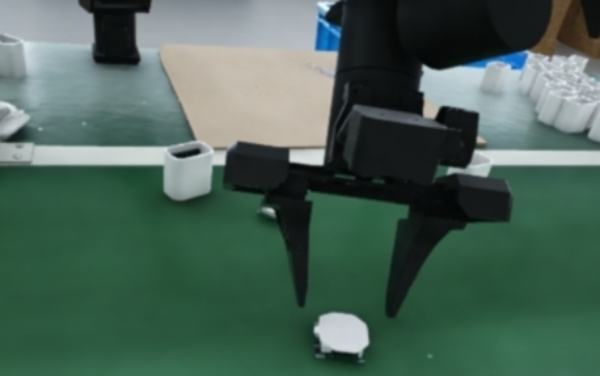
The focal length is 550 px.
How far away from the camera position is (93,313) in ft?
1.185

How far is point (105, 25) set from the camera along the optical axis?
76.5 cm

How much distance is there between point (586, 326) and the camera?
43.6 centimetres

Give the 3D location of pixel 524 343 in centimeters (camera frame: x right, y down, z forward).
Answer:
(16.7, 11.7, 40.6)

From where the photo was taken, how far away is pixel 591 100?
0.842m

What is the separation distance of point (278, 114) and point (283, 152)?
1.223 ft

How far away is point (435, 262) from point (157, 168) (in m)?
0.284

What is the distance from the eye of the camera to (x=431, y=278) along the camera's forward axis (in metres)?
0.461

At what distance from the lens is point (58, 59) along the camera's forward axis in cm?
77.9

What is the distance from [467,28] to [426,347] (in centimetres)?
21.1

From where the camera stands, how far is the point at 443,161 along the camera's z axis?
31.5 centimetres

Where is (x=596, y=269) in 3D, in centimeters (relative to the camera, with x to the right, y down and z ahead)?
(27.3, 7.7, 51.6)

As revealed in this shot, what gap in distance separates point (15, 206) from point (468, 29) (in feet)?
1.231

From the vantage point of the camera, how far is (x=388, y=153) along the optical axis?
30.0 centimetres
